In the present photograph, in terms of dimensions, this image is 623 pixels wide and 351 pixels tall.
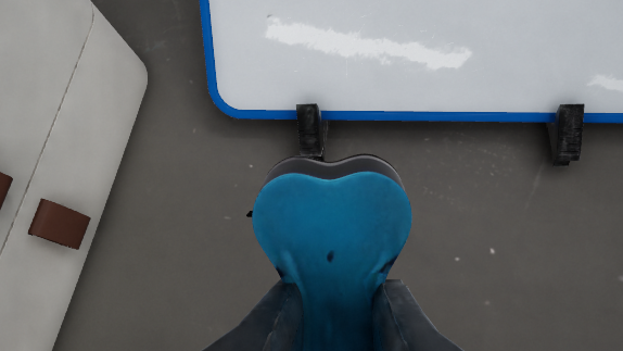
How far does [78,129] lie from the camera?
0.34 m

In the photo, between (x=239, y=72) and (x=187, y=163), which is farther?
(x=187, y=163)

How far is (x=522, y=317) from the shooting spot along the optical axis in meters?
0.32

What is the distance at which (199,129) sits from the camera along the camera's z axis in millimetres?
393

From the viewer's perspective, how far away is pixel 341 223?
134 millimetres

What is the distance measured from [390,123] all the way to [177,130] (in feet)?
0.47

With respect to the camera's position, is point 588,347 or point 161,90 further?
point 161,90

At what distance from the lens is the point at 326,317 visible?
14.0 cm

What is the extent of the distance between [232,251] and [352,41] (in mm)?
147

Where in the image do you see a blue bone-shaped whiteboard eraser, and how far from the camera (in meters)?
(338,251), 0.135 meters

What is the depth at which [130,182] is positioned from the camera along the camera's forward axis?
1.275ft

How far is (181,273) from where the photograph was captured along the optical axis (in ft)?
1.19

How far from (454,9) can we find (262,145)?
0.482ft

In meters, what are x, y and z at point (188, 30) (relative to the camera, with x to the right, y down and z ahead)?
(-0.090, -0.105, 0.422)

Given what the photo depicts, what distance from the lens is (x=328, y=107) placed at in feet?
1.16

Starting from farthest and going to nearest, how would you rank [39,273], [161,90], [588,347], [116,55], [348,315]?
1. [161,90]
2. [116,55]
3. [39,273]
4. [588,347]
5. [348,315]

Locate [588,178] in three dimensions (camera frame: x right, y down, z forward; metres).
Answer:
(0.164, 0.002, 0.341)

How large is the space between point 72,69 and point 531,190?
0.905 feet
